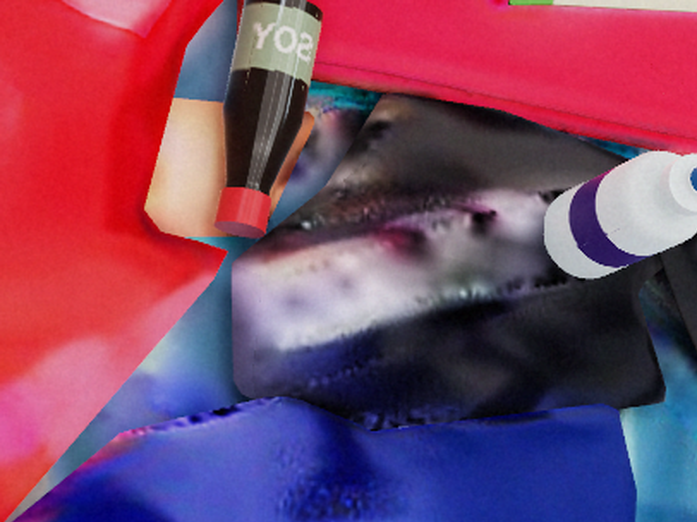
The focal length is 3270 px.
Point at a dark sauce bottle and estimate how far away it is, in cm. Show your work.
Pixel: (253, 167)
Edges: (223, 108), (301, 124)
Size in pixels = √((301 − 223)² + (124 − 108)²) = 80 px
True size ≈ 4.9 cm
Depth = focal length × true size / size in pixels = 3270 × 4.9 / 80 = 200.3 cm
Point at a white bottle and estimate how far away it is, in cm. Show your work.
Pixel: (663, 218)
Edges: (614, 168), (651, 255)
Size in pixels = √((651 − 614)² + (255 − 168)²) = 95 px
True size ≈ 5.8 cm
Depth = focal length × true size / size in pixels = 3270 × 5.8 / 95 = 199.6 cm
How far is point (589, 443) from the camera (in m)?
2.044
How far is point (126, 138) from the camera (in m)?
1.967
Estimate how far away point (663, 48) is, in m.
2.145
